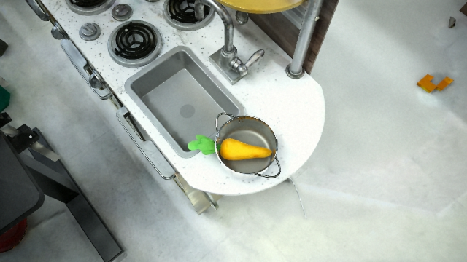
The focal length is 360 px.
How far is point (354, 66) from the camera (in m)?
1.54
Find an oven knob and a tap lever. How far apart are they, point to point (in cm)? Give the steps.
Oven knob: pixel (98, 84), depth ~ 92.5 cm
Tap lever: pixel (260, 54), depth ~ 82.2 cm
Gap in the image plane ~ 40.7 cm
Depth gap = 92.5 - 82.2 = 10.3 cm
Total distance = sqrt(gap in the image plane**2 + depth gap**2) = sqrt(40.7**2 + 10.3**2) = 42.0 cm
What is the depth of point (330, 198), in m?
1.33
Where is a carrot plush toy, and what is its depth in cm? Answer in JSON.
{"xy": [230, 147], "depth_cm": 76.0}
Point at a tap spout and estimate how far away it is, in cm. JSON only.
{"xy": [214, 6], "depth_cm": 70.7}
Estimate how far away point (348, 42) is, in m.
1.58
